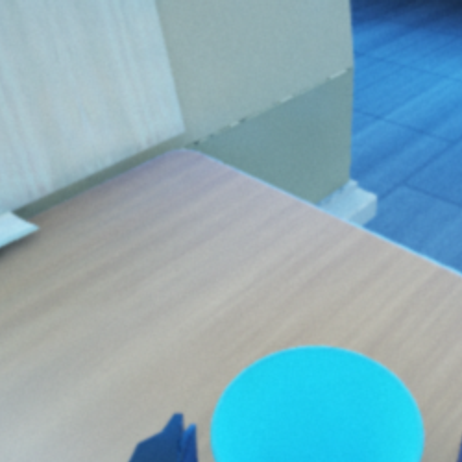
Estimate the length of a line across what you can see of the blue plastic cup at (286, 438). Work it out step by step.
Real span ≈ 4.3 cm
Endpoints: (211, 438), (422, 438)
Apparent span = 422 - 211 = 211 px
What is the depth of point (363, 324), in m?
0.221
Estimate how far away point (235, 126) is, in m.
0.366
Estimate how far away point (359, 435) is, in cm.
14.7
